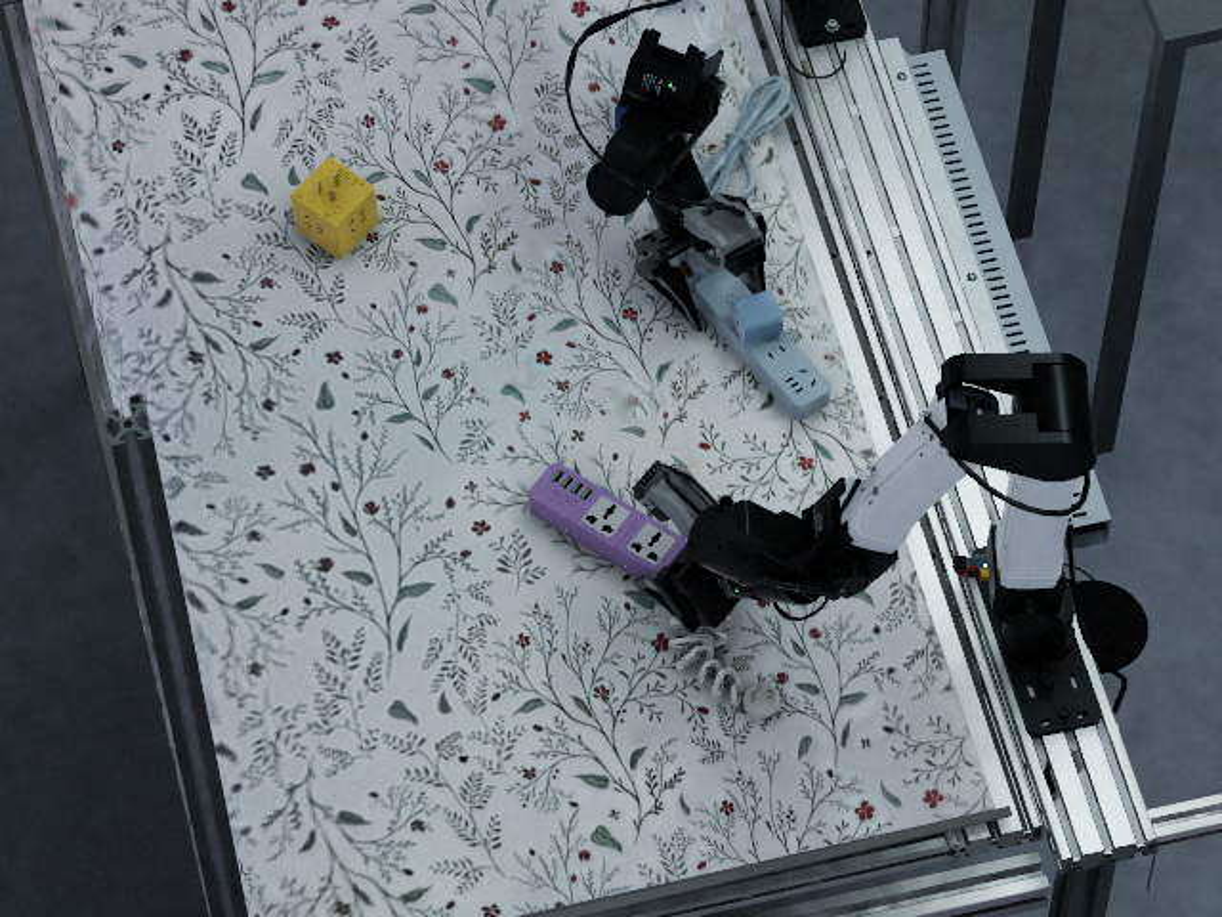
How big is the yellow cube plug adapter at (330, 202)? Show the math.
Real size ≈ 8.1 cm
Endpoints: (307, 179), (364, 236)
Size in the image = √((364 − 307)² + (236 − 179)²) = 81 px
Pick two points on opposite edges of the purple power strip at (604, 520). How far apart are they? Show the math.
Real size ≈ 5.5 cm
Endpoints: (588, 549), (618, 498)
Size in the image = √((618 − 588)² + (549 − 498)²) = 59 px
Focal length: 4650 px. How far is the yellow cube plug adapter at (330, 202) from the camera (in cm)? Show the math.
Depth = focal length × real size / size in the image = 4650 × 8.1 / 81 = 465.0 cm
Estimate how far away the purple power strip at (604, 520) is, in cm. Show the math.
Depth = focal length × real size / size in the image = 4650 × 5.5 / 59 = 433.5 cm
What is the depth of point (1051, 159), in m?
5.469
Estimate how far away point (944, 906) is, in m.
4.168
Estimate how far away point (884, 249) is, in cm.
448.1
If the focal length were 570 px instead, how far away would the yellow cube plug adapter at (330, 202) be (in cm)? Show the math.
Depth = focal length × real size / size in the image = 570 × 8.1 / 81 = 57.0 cm
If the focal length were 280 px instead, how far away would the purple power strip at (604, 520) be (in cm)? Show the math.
Depth = focal length × real size / size in the image = 280 × 5.5 / 59 = 26.1 cm
